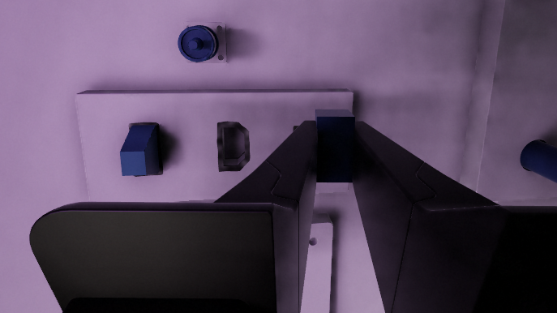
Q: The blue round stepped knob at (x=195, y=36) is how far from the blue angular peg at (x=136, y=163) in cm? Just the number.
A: 5.3
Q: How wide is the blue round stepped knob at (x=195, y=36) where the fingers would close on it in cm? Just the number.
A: 1.2
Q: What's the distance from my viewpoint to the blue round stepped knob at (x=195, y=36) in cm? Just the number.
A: 11.8
